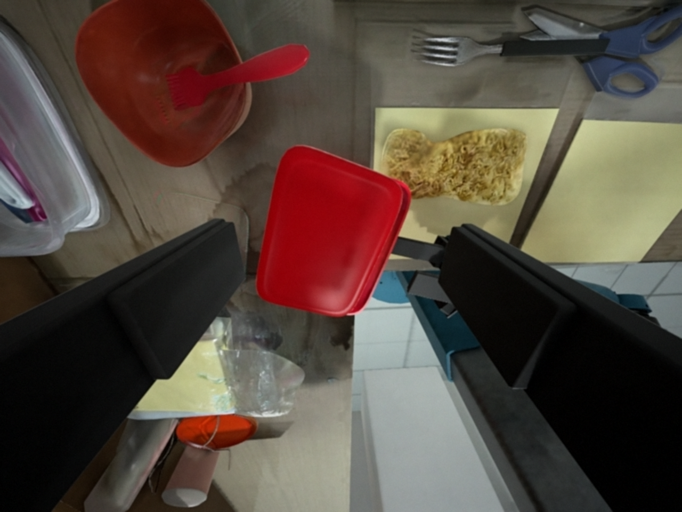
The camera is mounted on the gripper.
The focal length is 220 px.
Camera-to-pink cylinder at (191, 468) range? 567 mm
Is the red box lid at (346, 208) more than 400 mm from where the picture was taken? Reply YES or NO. NO
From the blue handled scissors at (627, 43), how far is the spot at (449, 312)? 354 mm
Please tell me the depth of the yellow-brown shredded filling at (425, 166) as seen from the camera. 287 mm
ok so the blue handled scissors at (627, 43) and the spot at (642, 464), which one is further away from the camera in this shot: the blue handled scissors at (627, 43)
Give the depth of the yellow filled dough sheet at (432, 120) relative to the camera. 270 mm
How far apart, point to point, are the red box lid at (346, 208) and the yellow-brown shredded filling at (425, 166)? 160 mm
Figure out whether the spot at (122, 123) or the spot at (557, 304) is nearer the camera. the spot at (557, 304)
